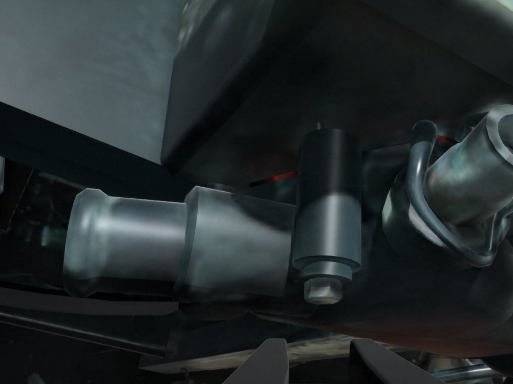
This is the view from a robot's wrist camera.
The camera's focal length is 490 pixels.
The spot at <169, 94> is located 10 cm from the end effector's fingertips.
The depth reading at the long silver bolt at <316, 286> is 11 cm.
